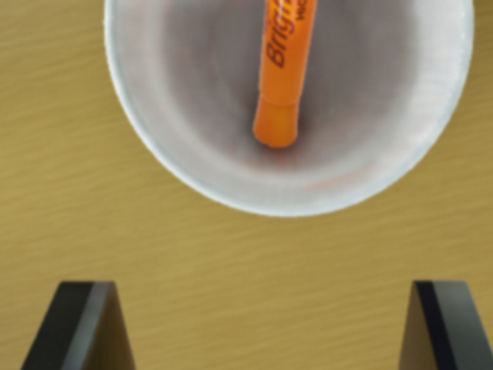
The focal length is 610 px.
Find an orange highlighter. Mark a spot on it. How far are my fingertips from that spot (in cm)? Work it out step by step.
Where the fingertips would meet: pixel (267, 320), depth ≈ 9.6 cm
Orange highlighter: pixel (295, 22), depth ≈ 21.5 cm
Forward = object depth - fingertip depth = 21.5 - 9.6 = 11.9 cm
Right of the fingertips ≈ 0.6 cm
Down from the fingertips ≈ -8.8 cm
Distance = sqrt(forward^2 + right^2 + down^2) = sqrt(11.9^2 + 0.6^2 + (-8.8)^2) = 14.8 cm
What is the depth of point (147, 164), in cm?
29.2
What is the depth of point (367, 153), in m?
0.238
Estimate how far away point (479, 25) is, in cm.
28.4
